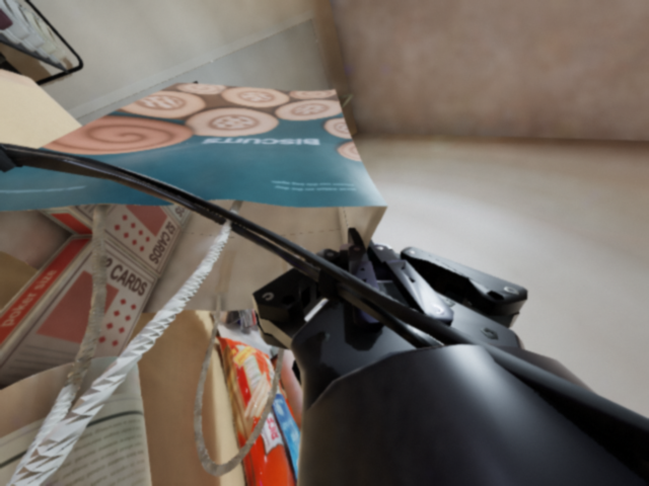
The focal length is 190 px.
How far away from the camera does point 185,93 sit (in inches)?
8.81

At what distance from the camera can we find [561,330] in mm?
543

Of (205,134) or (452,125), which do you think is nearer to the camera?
(205,134)

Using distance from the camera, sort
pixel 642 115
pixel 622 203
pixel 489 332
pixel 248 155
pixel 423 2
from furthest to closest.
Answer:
1. pixel 423 2
2. pixel 642 115
3. pixel 622 203
4. pixel 248 155
5. pixel 489 332

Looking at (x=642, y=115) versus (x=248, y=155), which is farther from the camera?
(x=642, y=115)

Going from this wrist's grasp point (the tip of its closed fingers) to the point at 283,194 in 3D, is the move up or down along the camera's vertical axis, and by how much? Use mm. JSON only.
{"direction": "up", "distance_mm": 21}

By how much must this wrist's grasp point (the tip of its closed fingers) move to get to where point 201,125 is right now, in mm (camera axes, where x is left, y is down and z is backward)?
(147, -110, -12)

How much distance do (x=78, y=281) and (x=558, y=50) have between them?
180.1 centimetres

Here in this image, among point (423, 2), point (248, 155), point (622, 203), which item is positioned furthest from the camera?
point (423, 2)

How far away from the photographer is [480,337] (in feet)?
0.223

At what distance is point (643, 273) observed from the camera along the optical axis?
567 mm

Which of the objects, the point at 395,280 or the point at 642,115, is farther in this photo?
the point at 642,115

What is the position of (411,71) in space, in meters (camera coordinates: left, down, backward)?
(-0.681, -1.350, -1.490)

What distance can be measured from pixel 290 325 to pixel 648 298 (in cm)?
102.8

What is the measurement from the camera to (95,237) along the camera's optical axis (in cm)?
8.2

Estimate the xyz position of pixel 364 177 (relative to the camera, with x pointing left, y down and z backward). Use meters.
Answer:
(-0.025, -0.041, -0.120)

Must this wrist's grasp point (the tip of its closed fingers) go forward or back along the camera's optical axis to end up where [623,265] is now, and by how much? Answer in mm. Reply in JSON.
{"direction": "forward", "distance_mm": 426}

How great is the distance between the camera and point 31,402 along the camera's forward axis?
0.267 ft

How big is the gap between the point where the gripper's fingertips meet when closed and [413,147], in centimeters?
180.0

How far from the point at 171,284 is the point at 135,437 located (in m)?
0.121

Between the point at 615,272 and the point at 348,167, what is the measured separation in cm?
101.3

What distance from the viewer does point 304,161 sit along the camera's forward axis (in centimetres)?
12.7

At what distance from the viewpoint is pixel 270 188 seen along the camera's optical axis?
98 mm

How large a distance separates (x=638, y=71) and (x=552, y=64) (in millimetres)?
296

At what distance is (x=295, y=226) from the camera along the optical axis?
246 millimetres

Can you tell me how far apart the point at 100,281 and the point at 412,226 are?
108.6 cm

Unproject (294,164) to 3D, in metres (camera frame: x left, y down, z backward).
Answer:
(0.019, -0.050, -0.122)
